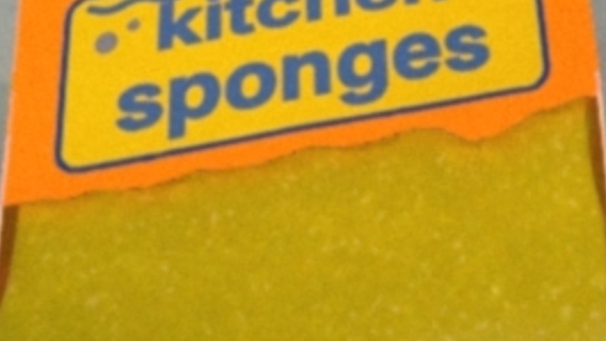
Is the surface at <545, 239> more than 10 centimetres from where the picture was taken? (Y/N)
Y
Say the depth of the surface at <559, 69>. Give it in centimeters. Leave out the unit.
16.7
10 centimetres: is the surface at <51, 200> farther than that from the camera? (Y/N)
Y
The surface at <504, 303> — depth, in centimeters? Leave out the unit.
15.6
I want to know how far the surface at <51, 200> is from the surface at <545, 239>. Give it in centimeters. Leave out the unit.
5.7
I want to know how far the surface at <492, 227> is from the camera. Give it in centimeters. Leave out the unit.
16.0
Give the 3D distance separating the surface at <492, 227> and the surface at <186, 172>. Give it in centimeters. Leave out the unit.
3.6
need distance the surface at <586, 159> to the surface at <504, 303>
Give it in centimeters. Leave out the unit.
2.1
